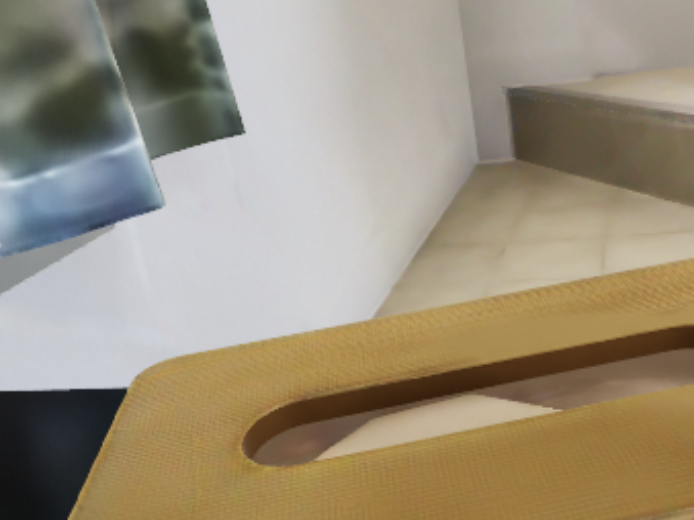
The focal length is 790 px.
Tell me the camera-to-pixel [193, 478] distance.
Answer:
Pixel [193, 478] sits about 203 millimetres away.
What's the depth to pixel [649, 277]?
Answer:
Looks like 259 millimetres.
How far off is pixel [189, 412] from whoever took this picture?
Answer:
The depth is 235 millimetres.
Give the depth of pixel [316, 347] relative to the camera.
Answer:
Approximately 259 millimetres.
